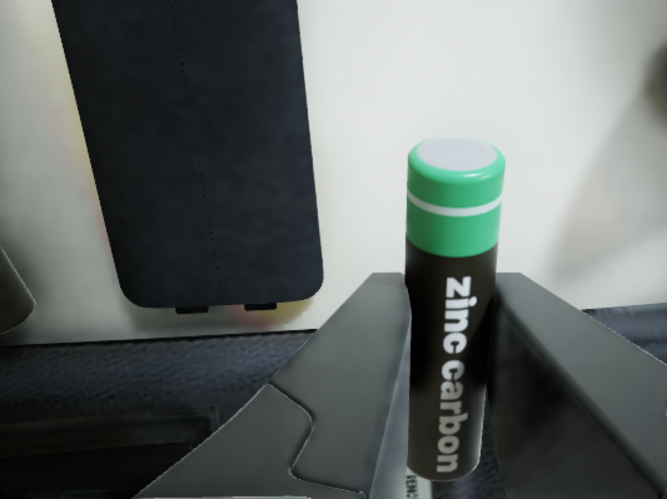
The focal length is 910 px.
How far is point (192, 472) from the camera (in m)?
0.06
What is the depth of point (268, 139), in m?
0.14
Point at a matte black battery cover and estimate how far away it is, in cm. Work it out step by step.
Location: (202, 90)
Endpoints: (90, 162), (311, 140)
Apparent size = √((311 − 90)² + (162 − 140)²) = 222 px
Physical size ≈ 3.5 cm
Depth = focal length × physical size ÷ apparent size = 910 × 3.5 ÷ 222 = 14.3 cm
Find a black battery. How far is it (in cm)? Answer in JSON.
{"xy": [447, 434], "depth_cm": 10.9}
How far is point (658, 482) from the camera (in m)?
0.06
